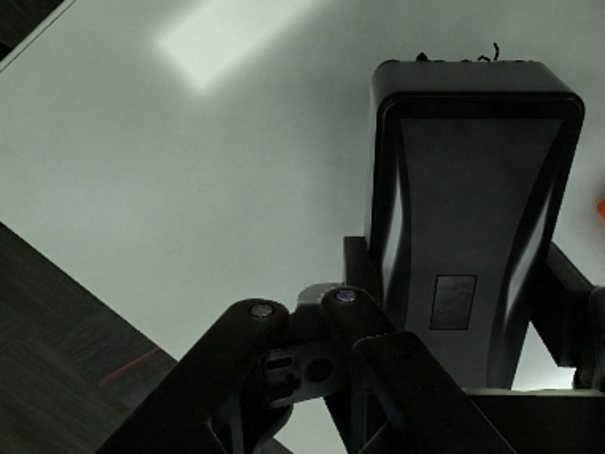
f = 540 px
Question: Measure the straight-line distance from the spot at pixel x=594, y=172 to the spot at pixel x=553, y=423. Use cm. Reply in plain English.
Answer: approx 15.4 centimeters

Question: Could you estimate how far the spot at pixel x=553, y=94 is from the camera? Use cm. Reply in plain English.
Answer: About 11.7 centimeters from the camera.

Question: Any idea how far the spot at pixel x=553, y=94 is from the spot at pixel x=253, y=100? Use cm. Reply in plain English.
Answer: My estimate is 11.3 centimeters.

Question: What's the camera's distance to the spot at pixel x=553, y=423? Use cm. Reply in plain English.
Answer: It's 8.5 centimeters away.

